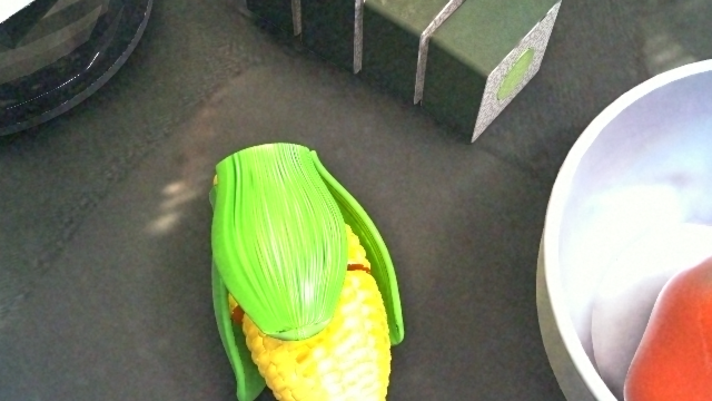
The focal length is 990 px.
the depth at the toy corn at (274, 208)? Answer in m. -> about 0.245 metres
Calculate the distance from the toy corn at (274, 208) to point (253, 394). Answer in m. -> about 0.052 metres
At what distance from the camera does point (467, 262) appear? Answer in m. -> about 0.289 metres
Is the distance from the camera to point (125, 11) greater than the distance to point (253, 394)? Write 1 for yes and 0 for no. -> 1
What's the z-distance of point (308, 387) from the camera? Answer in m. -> about 0.238 metres
